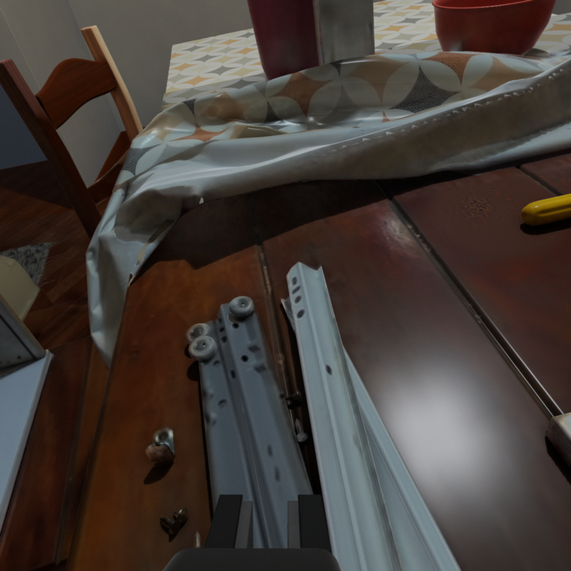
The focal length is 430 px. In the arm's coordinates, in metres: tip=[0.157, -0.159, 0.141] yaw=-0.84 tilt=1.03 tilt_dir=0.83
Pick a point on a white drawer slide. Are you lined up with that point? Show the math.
White drawer slide: at (367, 517)
Where the gripper would land if lowered vertically: below the picture
Gap right in the picture ≈ 0.030 m
Gap up in the picture ≈ 0.029 m
Picture right, in the arm's axes = (cos(yaw), sin(yaw)) = (cos(-0.84), sin(-0.84)) = (0.667, -0.745)
Picture up, in the arm's axes = (-sin(yaw), cos(yaw)) = (0.745, 0.667)
Move = gap right × picture right + gap up × picture up = 0.030 × (0.667, -0.745) + 0.029 × (0.745, 0.667) = (0.042, -0.003) m
Target = tip + move = (0.157, -0.159) + (0.042, -0.003) = (0.199, -0.162) m
Distance to move = √(0.042² + (-0.003)²) = 0.042 m
Lined up (within 0.02 m)? 0.042 ≥ 0.02, so no
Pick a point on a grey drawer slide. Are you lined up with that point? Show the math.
Grey drawer slide: at (226, 410)
Where the gripper would land if lowered vertically: below the picture
Gap right in the picture ≈ -0.040 m
Gap up in the picture ≈ 0.095 m
Picture right, in the arm's axes = (cos(yaw), sin(yaw)) = (cos(-0.84), sin(-0.84)) = (0.667, -0.745)
Picture up, in the arm's axes = (-sin(yaw), cos(yaw)) = (0.745, 0.667)
Move = gap right × picture right + gap up × picture up = -0.040 × (0.667, -0.745) + 0.095 × (0.745, 0.667) = (0.044, 0.093) m
Target = tip + move = (0.157, -0.159) + (0.044, 0.093) = (0.201, -0.066) m
Distance to move = √(0.044² + 0.093²) = 0.103 m
Lined up (within 0.02 m)? 0.103 ≥ 0.02, so no
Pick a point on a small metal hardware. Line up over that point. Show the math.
Small metal hardware: at (164, 448)
Where the gripper would land if lowered vertically: below the picture
Gap right in the picture ≈ -0.071 m
Gap up in the picture ≈ 0.072 m
Picture right, in the arm's axes = (cos(yaw), sin(yaw)) = (cos(-0.84), sin(-0.84)) = (0.667, -0.745)
Picture up, in the arm's axes = (-sin(yaw), cos(yaw)) = (0.745, 0.667)
Move = gap right × picture right + gap up × picture up = -0.071 × (0.667, -0.745) + 0.072 × (0.745, 0.667) = (0.006, 0.101) m
Target = tip + move = (0.157, -0.159) + (0.006, 0.101) = (0.163, -0.058) m
Distance to move = √(0.006² + 0.101²) = 0.101 m
Lined up before the move (within 0.02 m)? 0.101 ≥ 0.02, so no
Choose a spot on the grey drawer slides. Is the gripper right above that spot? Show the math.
Grey drawer slides: at (283, 482)
Where the gripper would land if lowered vertically: below the picture
Gap right in the picture ≈ -0.007 m
Gap up in the picture ≈ 0.051 m
Picture right, in the arm's axes = (cos(yaw), sin(yaw)) = (cos(-0.84), sin(-0.84)) = (0.667, -0.745)
Picture up, in the arm's axes = (-sin(yaw), cos(yaw)) = (0.745, 0.667)
Move = gap right × picture right + gap up × picture up = -0.007 × (0.667, -0.745) + 0.051 × (0.745, 0.667) = (0.033, 0.039) m
Target = tip + move = (0.157, -0.159) + (0.033, 0.039) = (0.190, -0.120) m
Distance to move = √(0.033² + 0.039²) = 0.051 m
Lined up (within 0.02 m)? 0.051 ≥ 0.02, so no
